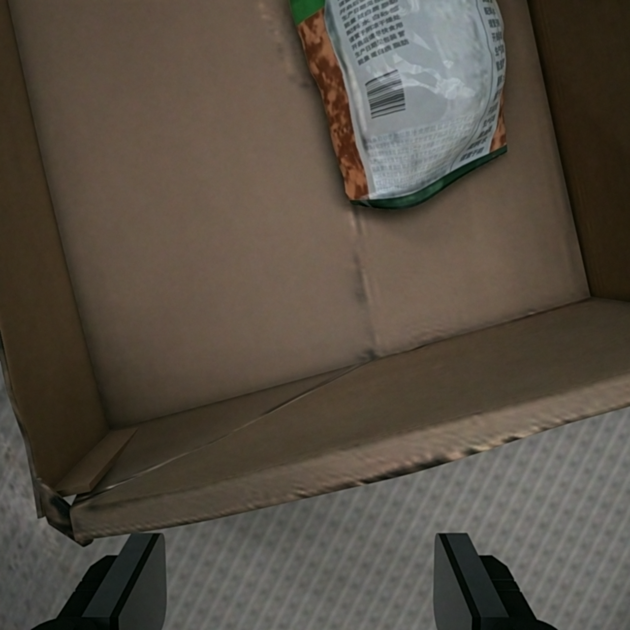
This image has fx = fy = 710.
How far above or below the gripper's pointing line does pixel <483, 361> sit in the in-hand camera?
Up by 2.3 centimetres
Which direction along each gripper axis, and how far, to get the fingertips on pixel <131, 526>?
Left by 5.5 centimetres, down by 1.7 centimetres and forward by 6.3 centimetres
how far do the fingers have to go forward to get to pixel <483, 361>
12.8 centimetres
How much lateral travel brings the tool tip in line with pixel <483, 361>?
Right by 7.1 centimetres
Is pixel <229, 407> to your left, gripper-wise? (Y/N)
Y
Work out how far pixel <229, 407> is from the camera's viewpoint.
31.7 centimetres
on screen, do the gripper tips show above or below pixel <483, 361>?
Below
